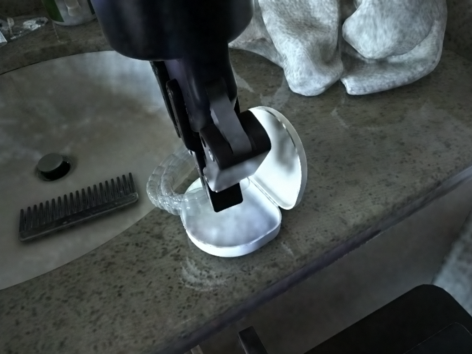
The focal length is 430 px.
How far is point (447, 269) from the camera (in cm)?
65.1
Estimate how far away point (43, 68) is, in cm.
58.0
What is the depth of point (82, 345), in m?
0.288
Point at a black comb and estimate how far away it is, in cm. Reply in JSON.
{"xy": [32, 231], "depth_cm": 52.3}
